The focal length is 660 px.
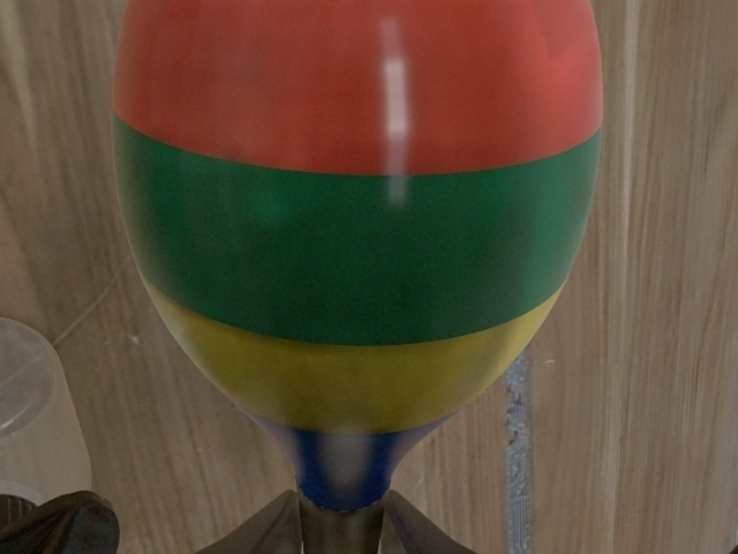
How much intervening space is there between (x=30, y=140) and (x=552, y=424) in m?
0.367

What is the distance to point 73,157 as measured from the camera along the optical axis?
269 millimetres

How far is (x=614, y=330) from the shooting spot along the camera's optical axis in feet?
1.545

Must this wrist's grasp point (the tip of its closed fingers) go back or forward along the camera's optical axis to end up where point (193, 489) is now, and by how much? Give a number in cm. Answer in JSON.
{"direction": "forward", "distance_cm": 21.2}

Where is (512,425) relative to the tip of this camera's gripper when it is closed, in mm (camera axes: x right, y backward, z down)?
(101, -321, 56)

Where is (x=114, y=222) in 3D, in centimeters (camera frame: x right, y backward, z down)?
(-11.1, -28.3, -2.4)

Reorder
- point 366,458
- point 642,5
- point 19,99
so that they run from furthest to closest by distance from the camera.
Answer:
point 642,5 → point 19,99 → point 366,458

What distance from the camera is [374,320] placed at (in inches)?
2.37

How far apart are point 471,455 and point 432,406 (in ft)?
1.225

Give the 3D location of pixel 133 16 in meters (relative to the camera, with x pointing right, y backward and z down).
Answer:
(-0.022, -0.061, -0.024)

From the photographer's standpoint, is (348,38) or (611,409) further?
(611,409)

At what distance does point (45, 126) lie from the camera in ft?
0.857

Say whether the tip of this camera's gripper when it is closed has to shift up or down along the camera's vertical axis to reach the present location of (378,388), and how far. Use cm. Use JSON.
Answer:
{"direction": "up", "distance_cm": 3.1}

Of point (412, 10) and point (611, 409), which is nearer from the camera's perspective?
point (412, 10)

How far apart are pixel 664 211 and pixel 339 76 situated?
18.41 inches

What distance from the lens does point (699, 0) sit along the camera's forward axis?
1.430 ft

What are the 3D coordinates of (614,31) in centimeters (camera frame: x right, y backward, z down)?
(14.9, -40.5, -14.9)

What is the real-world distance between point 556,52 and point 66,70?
0.830 feet

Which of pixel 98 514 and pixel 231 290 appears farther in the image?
pixel 98 514

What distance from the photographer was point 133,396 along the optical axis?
305mm

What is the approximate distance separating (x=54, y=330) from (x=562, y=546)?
1.310 feet

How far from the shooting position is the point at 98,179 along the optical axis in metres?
0.276

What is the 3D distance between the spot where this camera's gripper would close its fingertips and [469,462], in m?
0.326

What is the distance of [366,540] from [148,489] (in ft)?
0.804

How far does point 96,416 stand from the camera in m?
0.299

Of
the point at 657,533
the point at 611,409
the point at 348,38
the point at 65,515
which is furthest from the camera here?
the point at 657,533

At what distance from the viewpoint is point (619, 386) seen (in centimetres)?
48.9
